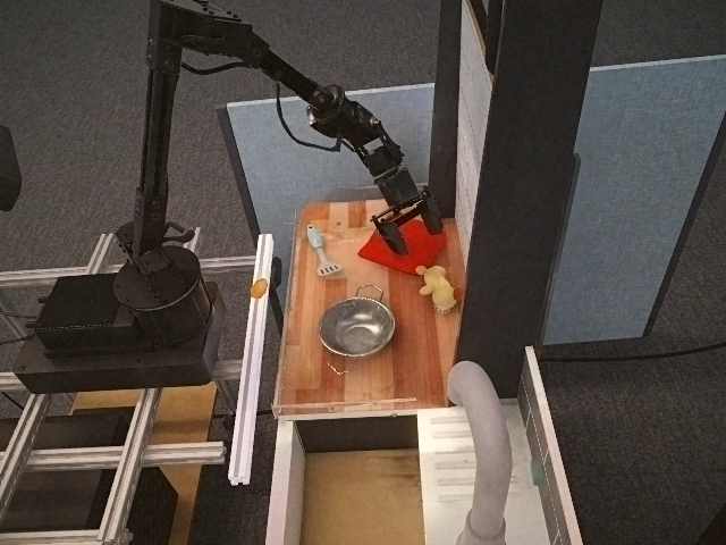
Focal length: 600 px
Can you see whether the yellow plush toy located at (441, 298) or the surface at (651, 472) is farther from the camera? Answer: the surface at (651, 472)
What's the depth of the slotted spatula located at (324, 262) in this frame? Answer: 87.0 centimetres
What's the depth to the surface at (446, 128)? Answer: 80.9 centimetres
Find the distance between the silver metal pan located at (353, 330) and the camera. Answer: 78.1 centimetres
